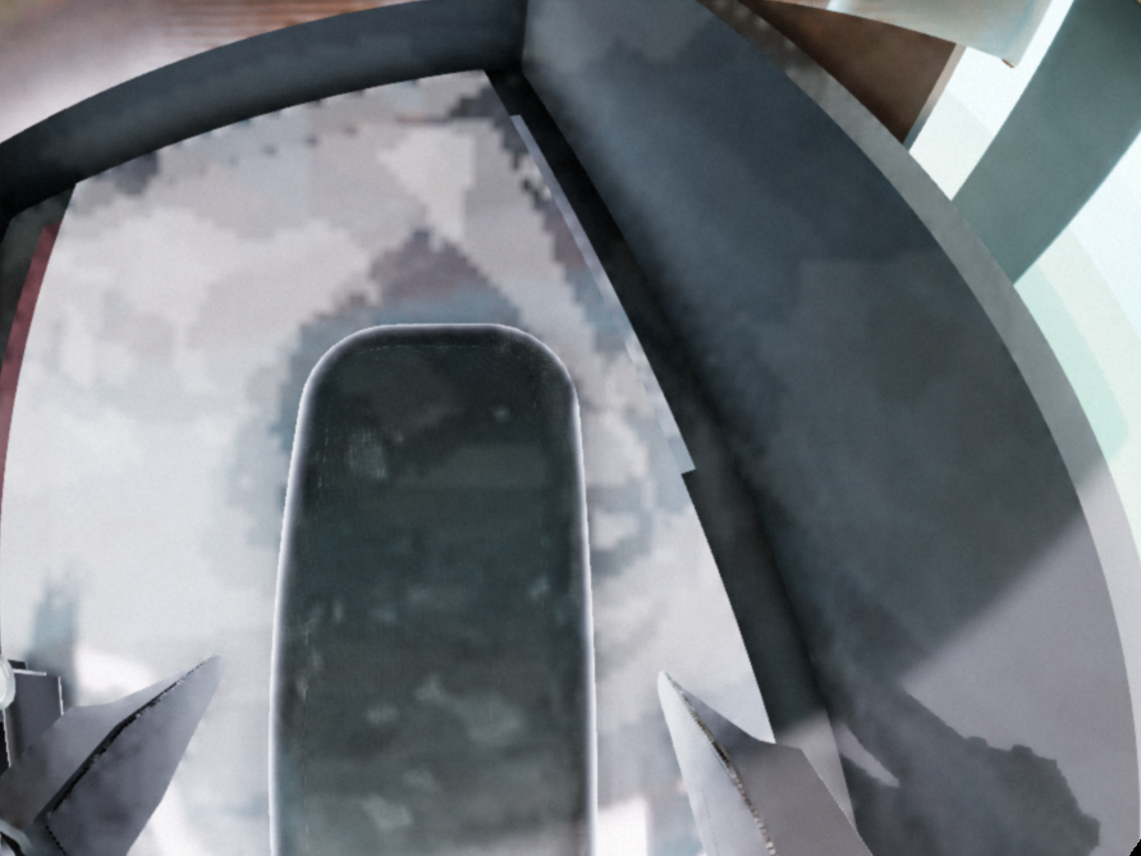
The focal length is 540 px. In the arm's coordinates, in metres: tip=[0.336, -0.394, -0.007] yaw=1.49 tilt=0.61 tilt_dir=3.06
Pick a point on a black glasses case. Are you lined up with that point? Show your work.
Black glasses case: at (404, 497)
Where the gripper would land if lowered vertically: (442, 669)
Offset right in the picture ≈ -0.005 m
Offset up in the picture ≈ 0.033 m
Picture right, in the arm's axes = (cos(yaw), sin(yaw)) = (cos(1.49), sin(1.49)) = (0.081, 0.997)
Picture up, in the arm's axes = (-sin(yaw), cos(yaw)) = (-0.997, 0.081)
Move = offset right · picture right + offset up · picture up = -0.005 · (0.081, 0.997) + 0.033 · (-0.997, 0.081) = (-0.033, -0.002) m
New position = tip + move = (0.336, -0.394) + (-0.033, -0.002) = (0.303, -0.396) m
Distance to move = √((-0.033)² + (-0.002)²) = 0.033 m
Lined up (within 0.02 m)? 0.033 ≥ 0.02, so no
